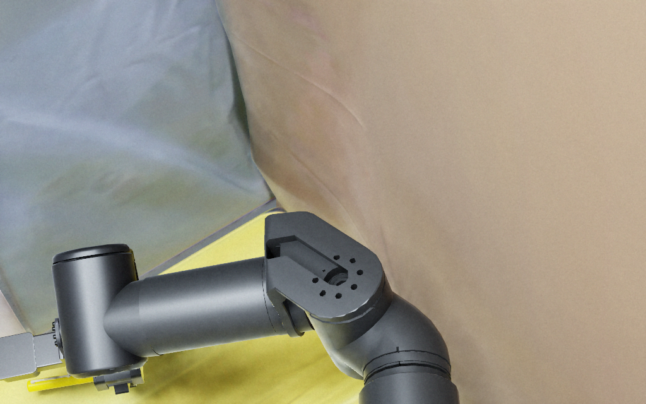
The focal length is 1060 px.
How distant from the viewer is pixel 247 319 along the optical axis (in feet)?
3.164

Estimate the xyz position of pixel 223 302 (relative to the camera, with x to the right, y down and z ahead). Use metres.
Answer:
(-0.091, 0.092, 0.965)

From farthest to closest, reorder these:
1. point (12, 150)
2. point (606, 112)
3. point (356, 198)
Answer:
point (356, 198) → point (12, 150) → point (606, 112)

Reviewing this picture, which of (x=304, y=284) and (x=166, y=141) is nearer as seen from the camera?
(x=304, y=284)

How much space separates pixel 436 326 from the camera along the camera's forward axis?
110.7 centimetres

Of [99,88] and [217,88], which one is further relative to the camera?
[217,88]

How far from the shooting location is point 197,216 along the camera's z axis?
1361 mm

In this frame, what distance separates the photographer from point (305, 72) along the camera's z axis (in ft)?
3.345

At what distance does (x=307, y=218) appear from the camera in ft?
3.108

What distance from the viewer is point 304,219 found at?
37.25 inches

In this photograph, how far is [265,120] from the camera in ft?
3.939

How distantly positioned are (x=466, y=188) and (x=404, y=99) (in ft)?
0.310

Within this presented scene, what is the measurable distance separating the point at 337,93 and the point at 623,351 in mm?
406

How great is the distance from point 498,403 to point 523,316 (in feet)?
0.652

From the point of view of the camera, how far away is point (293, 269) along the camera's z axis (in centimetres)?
91.5

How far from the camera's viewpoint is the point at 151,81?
107.4 centimetres

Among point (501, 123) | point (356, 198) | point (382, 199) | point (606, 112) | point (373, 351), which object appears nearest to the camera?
point (606, 112)

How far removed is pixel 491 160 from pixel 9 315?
683 millimetres

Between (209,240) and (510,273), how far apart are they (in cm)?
67.7

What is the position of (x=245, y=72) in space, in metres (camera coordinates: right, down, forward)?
(-0.082, -0.137, 1.127)

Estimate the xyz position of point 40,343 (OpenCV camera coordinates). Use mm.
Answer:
(-307, 154, 1151)

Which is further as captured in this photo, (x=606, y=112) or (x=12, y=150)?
(x=12, y=150)

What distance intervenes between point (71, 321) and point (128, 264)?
7.5cm
